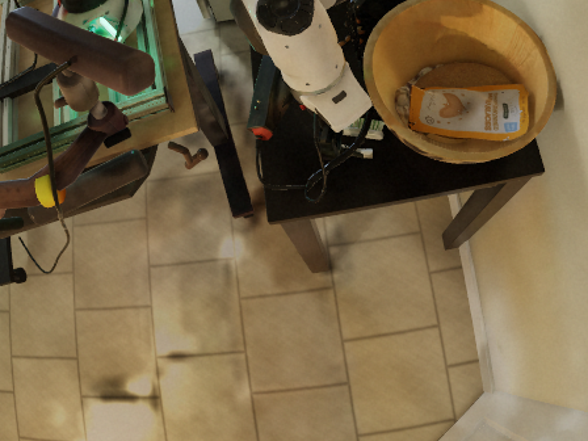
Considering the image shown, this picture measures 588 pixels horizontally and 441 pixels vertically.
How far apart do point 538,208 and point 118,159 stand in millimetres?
803

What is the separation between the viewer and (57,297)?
163.4 centimetres

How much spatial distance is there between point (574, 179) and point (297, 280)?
3.274ft

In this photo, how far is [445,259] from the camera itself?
151.4cm

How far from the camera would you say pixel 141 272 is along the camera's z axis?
1.621 m

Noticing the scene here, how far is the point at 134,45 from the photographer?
984mm

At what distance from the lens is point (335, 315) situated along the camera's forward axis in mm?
1515

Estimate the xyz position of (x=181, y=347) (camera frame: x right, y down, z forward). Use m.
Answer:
(-0.364, 0.416, 1.545)

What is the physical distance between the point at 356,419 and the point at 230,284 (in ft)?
1.910

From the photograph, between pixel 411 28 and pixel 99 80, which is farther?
pixel 411 28

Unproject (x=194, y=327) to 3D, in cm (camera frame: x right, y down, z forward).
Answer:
(-32.0, 35.0, 155.6)

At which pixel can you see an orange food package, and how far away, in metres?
(446, 108), 0.739 metres

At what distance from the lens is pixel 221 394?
1.494 metres

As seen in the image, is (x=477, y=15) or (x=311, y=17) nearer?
(x=311, y=17)

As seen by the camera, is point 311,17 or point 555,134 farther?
point 555,134

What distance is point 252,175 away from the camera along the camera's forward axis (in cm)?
166.0

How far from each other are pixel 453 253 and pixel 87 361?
4.194 feet

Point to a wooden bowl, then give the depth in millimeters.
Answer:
(419, 20), 773 millimeters

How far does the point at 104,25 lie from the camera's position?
865 millimetres
